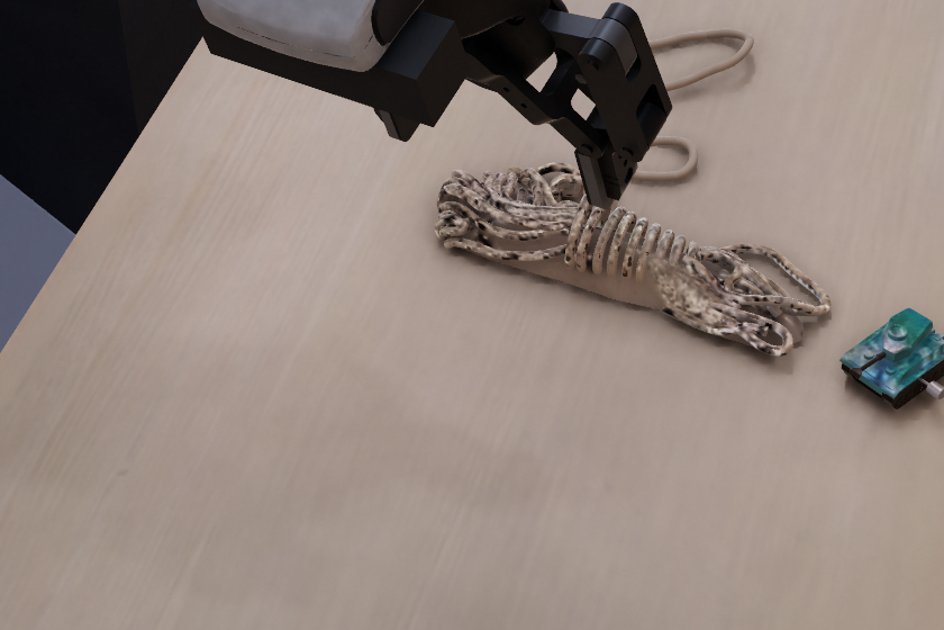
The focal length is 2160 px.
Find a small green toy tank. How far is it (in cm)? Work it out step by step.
Location: (893, 375)
Endpoints: (872, 392), (943, 336)
Size in the image = √((943 - 872)² + (392 - 336)²) = 90 px
Actual size ≈ 4.5 cm
Depth = focal length × actual size / size in the image = 2160 × 4.5 / 90 = 108.0 cm
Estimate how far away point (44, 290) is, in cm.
113.0
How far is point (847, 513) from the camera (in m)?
1.004
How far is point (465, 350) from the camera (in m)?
1.089
